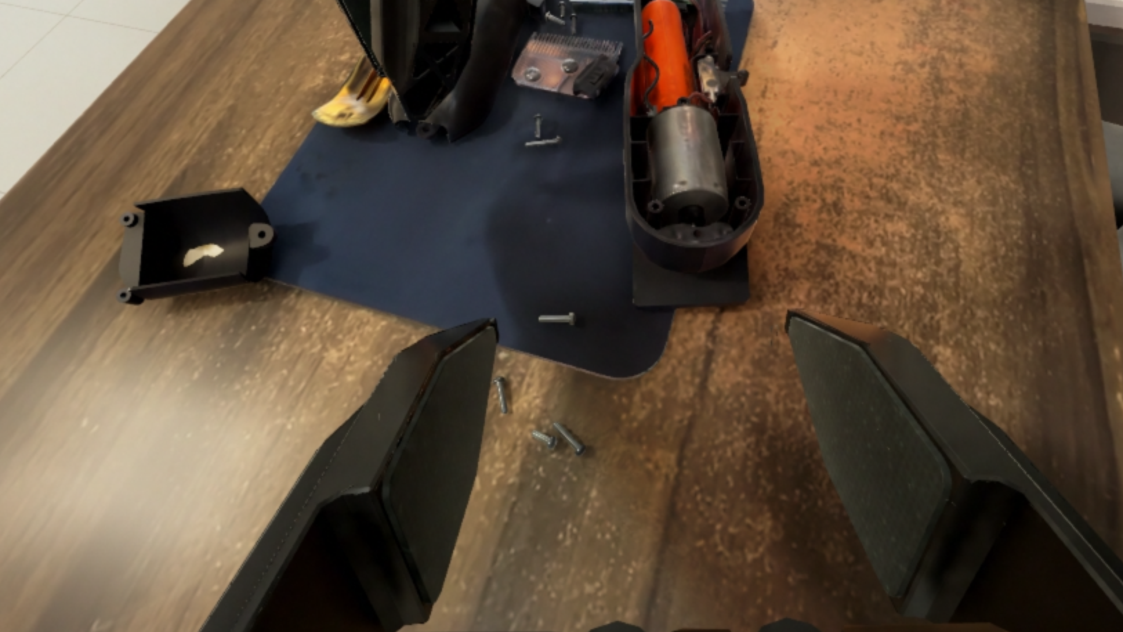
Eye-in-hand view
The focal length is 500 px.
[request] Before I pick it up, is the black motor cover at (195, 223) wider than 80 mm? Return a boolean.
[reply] false
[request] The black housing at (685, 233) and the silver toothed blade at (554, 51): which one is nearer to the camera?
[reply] the black housing
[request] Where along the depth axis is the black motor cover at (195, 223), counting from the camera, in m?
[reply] roughly 0.202 m
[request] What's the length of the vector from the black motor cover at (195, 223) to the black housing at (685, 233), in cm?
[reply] roughly 19.6 cm
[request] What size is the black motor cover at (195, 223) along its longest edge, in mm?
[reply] roughly 60 mm
